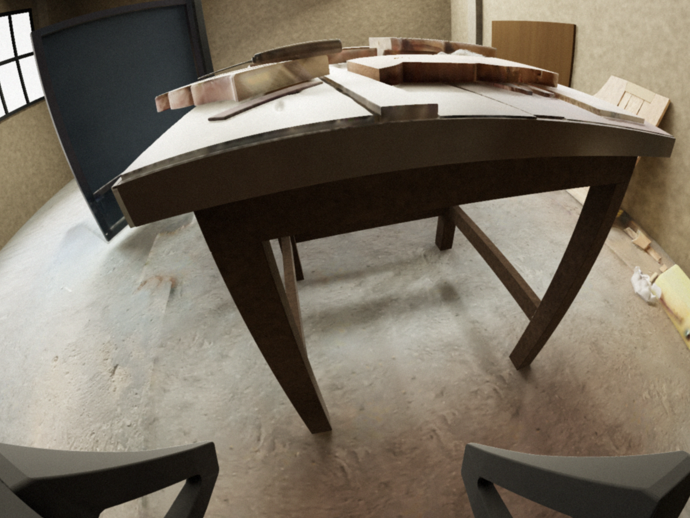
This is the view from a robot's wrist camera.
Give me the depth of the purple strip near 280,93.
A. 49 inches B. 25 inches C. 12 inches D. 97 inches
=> C
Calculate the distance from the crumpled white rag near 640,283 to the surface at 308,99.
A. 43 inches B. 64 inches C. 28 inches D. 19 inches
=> B
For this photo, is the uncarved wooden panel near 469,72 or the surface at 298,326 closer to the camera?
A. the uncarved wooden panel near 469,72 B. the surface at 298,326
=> A
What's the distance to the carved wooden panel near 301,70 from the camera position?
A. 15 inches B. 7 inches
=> A
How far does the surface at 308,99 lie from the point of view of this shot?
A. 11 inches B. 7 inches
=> A
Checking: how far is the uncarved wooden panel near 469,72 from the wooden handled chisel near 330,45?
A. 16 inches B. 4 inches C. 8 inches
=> C
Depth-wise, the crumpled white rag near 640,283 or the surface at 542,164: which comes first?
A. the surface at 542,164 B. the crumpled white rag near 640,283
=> A
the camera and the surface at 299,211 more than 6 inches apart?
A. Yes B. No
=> A
